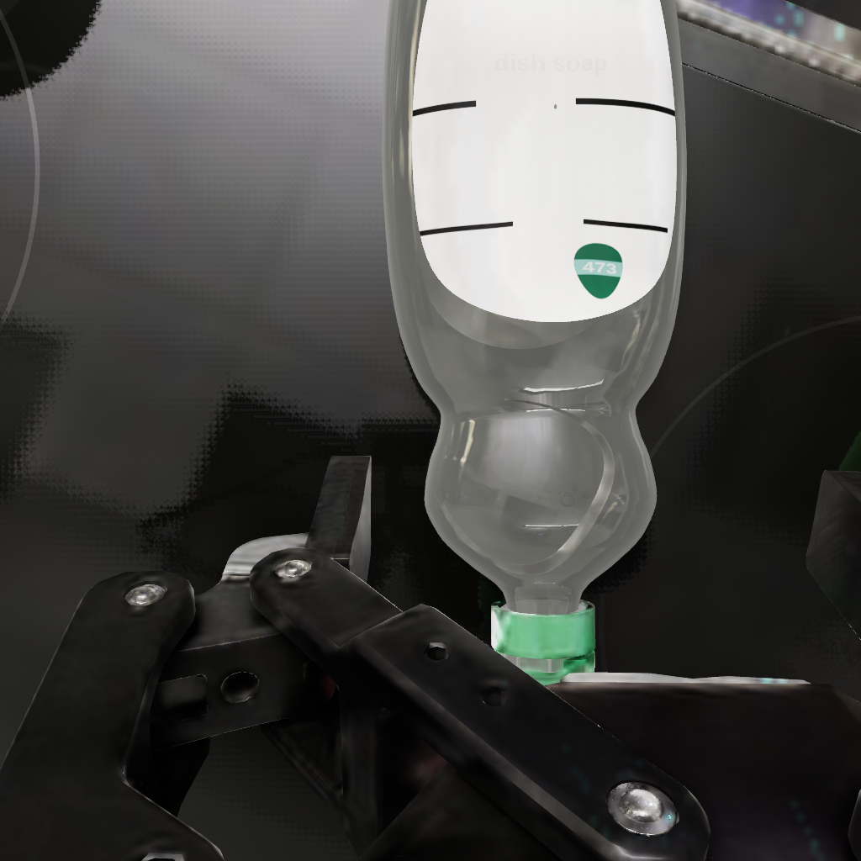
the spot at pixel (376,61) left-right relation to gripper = left
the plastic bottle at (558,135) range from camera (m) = 0.220
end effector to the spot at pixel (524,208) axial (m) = 0.070
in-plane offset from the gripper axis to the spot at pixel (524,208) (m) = left: 0.007 / up: 0.046
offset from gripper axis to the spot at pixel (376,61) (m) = left: 0.050 / up: 0.083
